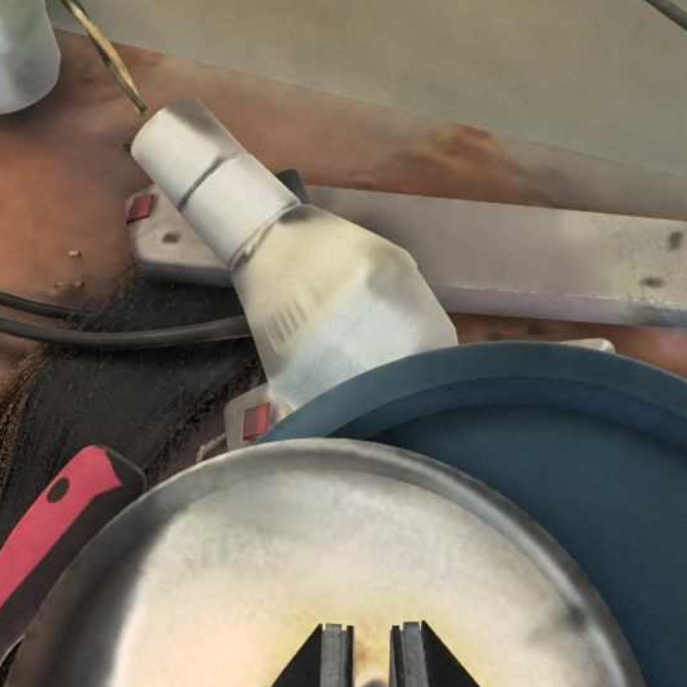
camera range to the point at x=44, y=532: 25 centimeters
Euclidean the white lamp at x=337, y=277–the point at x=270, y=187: 4 centimeters
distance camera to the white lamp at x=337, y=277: 24 centimeters
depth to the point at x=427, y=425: 17 centimeters
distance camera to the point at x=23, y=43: 34 centimeters
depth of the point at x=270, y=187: 25 centimeters
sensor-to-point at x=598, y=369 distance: 16 centimeters
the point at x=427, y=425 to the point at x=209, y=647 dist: 7 centimeters
